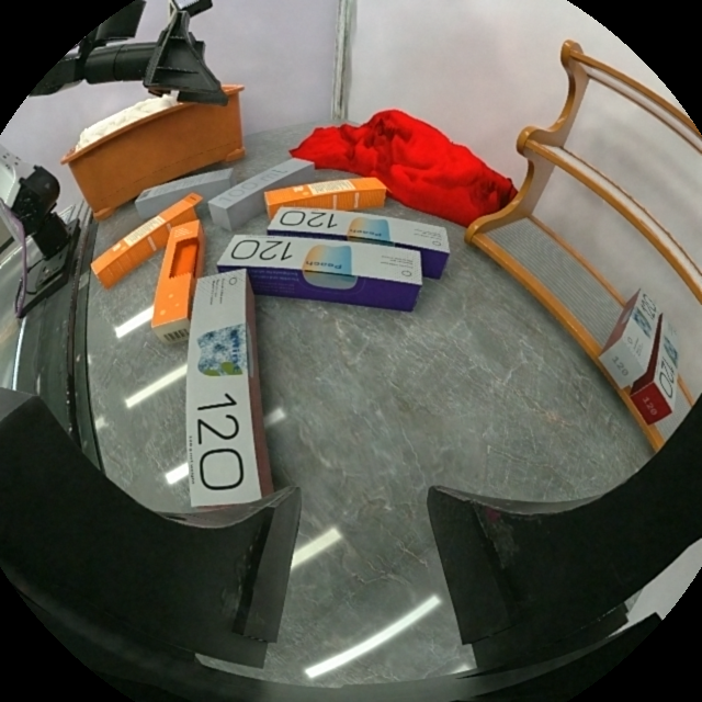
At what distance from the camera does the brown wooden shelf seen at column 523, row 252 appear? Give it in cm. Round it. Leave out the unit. 31
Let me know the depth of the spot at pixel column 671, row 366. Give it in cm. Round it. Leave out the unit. 18
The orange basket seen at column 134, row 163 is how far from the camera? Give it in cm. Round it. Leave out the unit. 32
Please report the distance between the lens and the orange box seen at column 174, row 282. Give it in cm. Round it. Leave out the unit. 23
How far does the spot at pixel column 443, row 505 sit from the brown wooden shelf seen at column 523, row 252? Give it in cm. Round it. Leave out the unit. 34
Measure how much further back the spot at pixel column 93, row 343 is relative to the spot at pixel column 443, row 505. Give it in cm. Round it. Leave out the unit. 14
